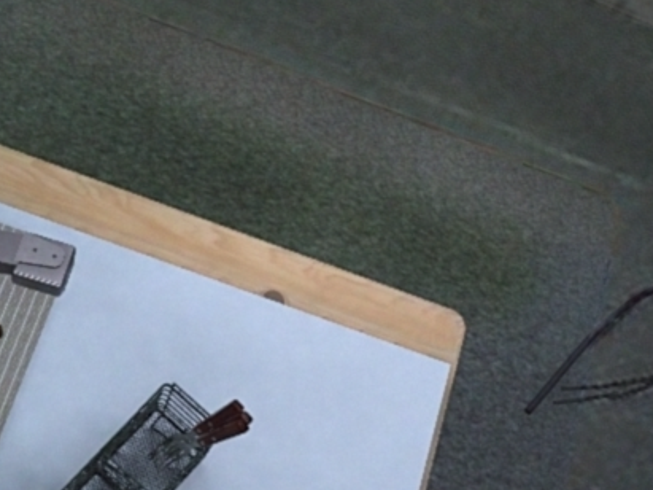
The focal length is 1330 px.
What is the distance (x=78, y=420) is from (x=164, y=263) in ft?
0.75

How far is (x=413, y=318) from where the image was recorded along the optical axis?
5.737ft

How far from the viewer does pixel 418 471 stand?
5.402 ft

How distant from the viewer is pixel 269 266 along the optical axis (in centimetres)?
172.8

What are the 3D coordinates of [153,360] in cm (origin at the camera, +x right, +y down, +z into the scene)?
(-20.9, 14.0, 162.2)

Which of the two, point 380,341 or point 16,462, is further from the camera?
point 380,341

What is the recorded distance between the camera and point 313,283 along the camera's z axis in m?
1.73

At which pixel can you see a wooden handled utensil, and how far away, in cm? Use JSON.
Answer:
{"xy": [229, 428], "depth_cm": 140.7}

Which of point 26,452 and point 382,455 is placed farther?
point 382,455

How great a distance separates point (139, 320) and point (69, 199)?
18.6 centimetres

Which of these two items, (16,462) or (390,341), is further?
(390,341)

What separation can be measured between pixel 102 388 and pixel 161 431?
3.39 inches

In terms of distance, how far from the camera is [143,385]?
1.61m

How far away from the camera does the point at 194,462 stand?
4.770 ft

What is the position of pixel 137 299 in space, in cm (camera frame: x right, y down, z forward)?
(-23.1, 6.8, 164.7)

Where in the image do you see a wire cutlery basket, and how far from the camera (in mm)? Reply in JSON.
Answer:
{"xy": [115, 444], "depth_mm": 1490}

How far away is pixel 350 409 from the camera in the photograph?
1.66 m

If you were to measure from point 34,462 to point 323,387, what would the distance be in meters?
0.36

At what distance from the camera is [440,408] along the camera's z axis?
1.71 meters
